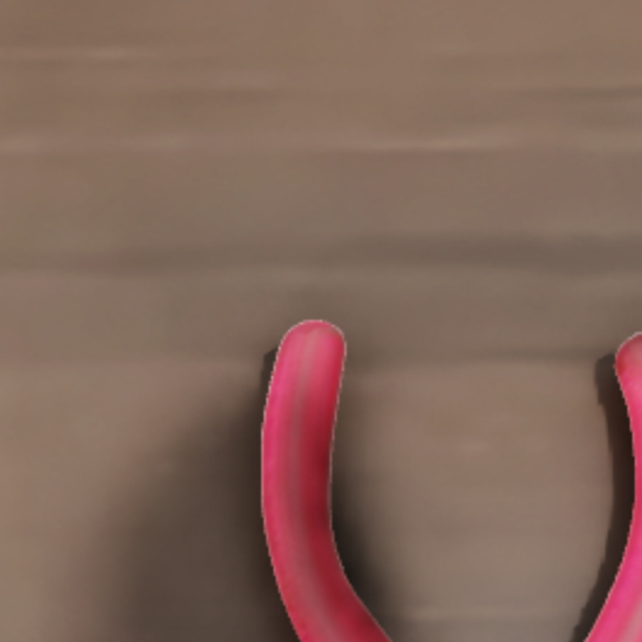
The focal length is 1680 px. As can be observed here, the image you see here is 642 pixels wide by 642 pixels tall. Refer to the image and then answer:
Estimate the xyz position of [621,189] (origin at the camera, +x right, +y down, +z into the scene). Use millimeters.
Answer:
(47, -21, 274)

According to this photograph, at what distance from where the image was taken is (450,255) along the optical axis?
267mm

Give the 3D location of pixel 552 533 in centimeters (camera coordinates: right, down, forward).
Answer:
(3.4, 3.1, 24.6)

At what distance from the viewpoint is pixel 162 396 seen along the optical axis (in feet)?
0.831

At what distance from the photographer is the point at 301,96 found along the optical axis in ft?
0.918

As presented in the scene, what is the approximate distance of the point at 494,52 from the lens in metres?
0.286

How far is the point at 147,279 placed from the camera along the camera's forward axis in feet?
0.861

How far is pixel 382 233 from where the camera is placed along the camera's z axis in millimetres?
268

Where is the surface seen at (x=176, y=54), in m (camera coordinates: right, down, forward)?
(-0.024, -0.044, 0.283)

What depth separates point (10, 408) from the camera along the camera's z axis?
251 millimetres

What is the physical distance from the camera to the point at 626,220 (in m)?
0.271

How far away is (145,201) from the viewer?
0.883 ft
